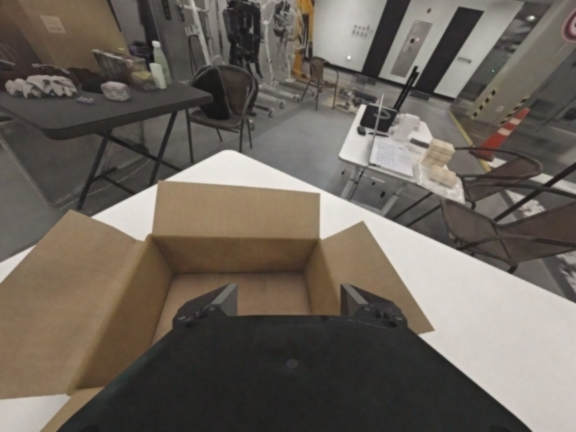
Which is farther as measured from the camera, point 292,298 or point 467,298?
point 467,298

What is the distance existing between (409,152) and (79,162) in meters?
2.178

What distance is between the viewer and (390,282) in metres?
0.181

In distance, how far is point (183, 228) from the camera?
0.756ft

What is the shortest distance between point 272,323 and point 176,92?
1346 mm

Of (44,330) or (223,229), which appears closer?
(44,330)

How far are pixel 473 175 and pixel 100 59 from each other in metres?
2.274

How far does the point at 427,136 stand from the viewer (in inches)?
54.26

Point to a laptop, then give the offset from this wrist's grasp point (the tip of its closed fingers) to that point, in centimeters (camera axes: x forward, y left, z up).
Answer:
[391,158], offset (82.0, -55.0, 37.0)

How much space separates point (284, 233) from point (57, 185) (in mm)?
1810

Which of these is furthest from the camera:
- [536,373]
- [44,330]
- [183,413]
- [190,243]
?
[536,373]

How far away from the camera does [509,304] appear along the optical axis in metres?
0.369

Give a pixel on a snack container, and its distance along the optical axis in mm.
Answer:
[127,64], 904 mm

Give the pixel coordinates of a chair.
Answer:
(553, 223)

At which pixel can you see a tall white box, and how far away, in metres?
[405, 124], 1.141 metres

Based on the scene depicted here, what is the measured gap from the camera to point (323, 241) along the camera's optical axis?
257 millimetres

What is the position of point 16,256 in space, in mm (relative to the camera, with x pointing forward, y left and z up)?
(274, 406, -60)

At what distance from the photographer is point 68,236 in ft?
0.534

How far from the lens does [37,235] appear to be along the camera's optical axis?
42.91 inches

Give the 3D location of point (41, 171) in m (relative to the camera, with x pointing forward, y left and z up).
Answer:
(1.110, 1.488, 0.270)

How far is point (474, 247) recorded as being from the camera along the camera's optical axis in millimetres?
1021
